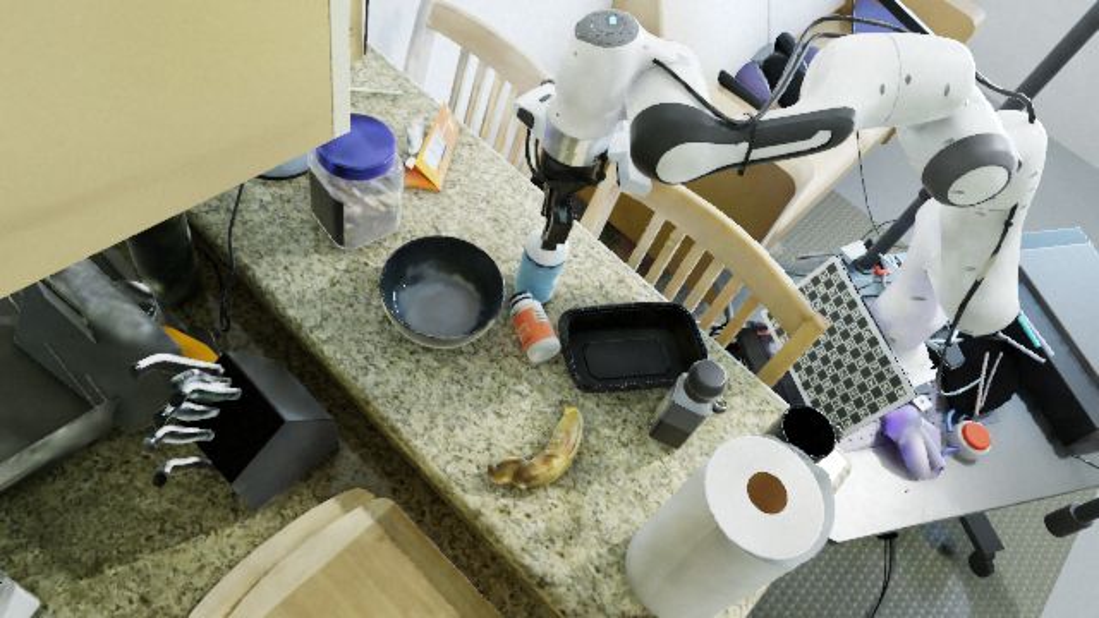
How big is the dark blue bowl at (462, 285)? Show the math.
Physical size ≈ 18.2 cm
Edges: (379, 291), (504, 291)
Size in the image = 504 − 379 = 125 px
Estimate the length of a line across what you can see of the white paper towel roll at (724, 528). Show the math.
Physical size ≈ 13.5 cm
Edges: (681, 485), (775, 579)
Size in the image = √((775 − 681)² + (579 − 485)²) = 133 px
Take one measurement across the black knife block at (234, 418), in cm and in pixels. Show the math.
Physical size ≈ 17.3 cm
Edges: (233, 352), (237, 492)
Size in the image = √((237 − 233)² + (492 − 352)²) = 140 px
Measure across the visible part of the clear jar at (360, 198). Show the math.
Physical size ≈ 13.8 cm
Edges: (311, 198), (401, 198)
Size in the image = 401 − 311 = 90 px
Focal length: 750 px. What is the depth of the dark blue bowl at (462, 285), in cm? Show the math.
Distance = focal length × physical size ÷ size in the image = 750 × 18.2 ÷ 125 = 109.2 cm
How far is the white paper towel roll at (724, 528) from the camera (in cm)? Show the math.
Distance = focal length × physical size ÷ size in the image = 750 × 13.5 ÷ 133 = 76.1 cm
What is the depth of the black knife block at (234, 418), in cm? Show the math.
Distance = focal length × physical size ÷ size in the image = 750 × 17.3 ÷ 140 = 92.7 cm
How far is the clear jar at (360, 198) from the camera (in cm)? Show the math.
Distance = focal length × physical size ÷ size in the image = 750 × 13.8 ÷ 90 = 115.0 cm
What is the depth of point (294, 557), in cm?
99.5
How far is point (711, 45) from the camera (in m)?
2.293
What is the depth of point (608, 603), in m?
0.965
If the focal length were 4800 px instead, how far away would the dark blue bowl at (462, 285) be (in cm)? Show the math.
Distance = focal length × physical size ÷ size in the image = 4800 × 18.2 ÷ 125 = 698.9 cm
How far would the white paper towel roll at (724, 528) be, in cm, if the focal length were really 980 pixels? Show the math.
Distance = focal length × physical size ÷ size in the image = 980 × 13.5 ÷ 133 = 99.5 cm
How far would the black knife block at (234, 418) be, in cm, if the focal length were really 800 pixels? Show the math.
Distance = focal length × physical size ÷ size in the image = 800 × 17.3 ÷ 140 = 98.9 cm
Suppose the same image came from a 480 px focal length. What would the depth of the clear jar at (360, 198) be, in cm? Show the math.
Distance = focal length × physical size ÷ size in the image = 480 × 13.8 ÷ 90 = 73.6 cm
